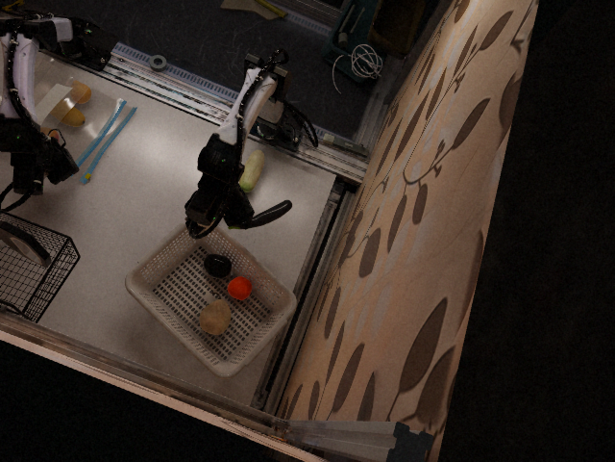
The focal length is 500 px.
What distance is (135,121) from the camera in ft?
4.657

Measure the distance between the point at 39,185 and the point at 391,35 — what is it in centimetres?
115.4

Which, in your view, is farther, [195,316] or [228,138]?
[195,316]

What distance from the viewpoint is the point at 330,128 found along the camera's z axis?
1.531 meters

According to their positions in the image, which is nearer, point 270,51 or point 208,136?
point 208,136

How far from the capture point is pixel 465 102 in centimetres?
67.2

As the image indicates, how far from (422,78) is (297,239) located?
52.9 centimetres

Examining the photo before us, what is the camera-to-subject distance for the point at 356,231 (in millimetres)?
1182

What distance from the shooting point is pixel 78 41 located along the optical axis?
4.604 ft

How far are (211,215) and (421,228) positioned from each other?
1.658 ft

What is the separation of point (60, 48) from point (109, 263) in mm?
662

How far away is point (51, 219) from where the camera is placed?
128.0cm

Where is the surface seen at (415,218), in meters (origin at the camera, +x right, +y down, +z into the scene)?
(0.146, -0.016, 0.679)

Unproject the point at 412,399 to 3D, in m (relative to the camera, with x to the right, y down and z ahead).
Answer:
(0.093, 0.150, 0.446)

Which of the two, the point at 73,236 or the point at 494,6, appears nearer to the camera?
the point at 494,6

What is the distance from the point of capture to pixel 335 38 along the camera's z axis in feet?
5.390

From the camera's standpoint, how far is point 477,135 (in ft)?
1.865
